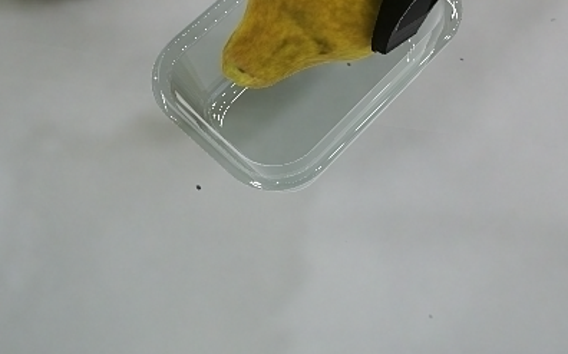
Of the spot at (56, 66) and the spot at (268, 73), the one nearer the lens is the spot at (268, 73).
The distance from the camera to the spot at (521, 42) comes out to 33 cm.
The range from the camera to the spot at (142, 245) is 32 cm.
From the viewpoint of this photo, the spot at (66, 284) is 32 cm away.
The range from the camera to the spot at (379, 187) is 32 cm.
The spot at (147, 283) lies at a distance from the spot at (142, 245) of about 2 cm.
Going straight from the spot at (66, 284) to the spot at (521, 42) covers 27 cm.
The spot at (268, 73) lies at a distance from the spot at (379, 187) of about 9 cm.
